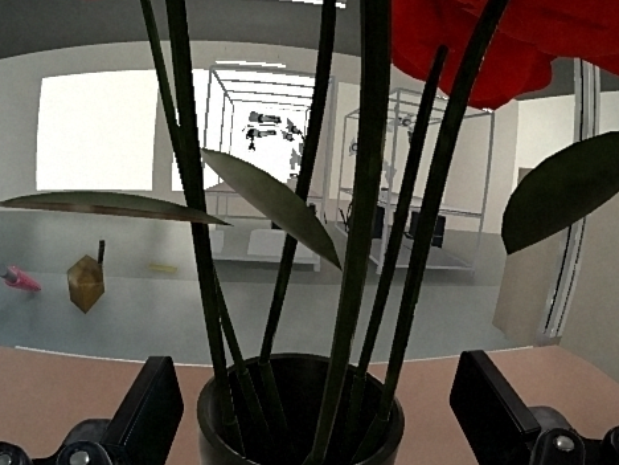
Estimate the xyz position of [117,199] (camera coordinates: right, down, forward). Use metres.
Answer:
(-0.049, -0.009, 0.080)

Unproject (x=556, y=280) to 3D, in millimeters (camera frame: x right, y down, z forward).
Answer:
(493, 87, 583)

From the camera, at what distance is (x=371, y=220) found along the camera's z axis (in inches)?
2.62

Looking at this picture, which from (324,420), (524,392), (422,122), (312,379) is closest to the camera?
(324,420)

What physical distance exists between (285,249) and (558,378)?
558 mm

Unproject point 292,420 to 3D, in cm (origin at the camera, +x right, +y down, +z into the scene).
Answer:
(-0.9, 10.9, 18.6)

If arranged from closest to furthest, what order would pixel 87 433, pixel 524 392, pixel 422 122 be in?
pixel 87 433
pixel 422 122
pixel 524 392

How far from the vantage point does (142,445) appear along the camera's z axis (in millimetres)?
64

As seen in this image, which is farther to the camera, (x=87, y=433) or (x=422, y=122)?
(x=422, y=122)

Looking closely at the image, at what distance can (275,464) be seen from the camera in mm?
168

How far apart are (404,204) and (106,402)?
38.9 centimetres

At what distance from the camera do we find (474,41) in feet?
0.228

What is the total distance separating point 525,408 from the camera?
0.068m

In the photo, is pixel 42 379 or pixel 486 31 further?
pixel 42 379

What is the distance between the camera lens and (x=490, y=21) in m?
0.067

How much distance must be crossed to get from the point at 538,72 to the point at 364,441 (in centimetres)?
18.4

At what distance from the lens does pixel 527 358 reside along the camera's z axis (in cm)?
50.7

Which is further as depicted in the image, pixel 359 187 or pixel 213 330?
pixel 213 330

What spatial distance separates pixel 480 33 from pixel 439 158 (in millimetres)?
33

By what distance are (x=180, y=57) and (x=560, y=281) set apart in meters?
0.740

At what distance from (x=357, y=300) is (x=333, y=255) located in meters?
0.021

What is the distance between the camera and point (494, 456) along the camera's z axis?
68 millimetres

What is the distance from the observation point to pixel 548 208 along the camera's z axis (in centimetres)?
6.0
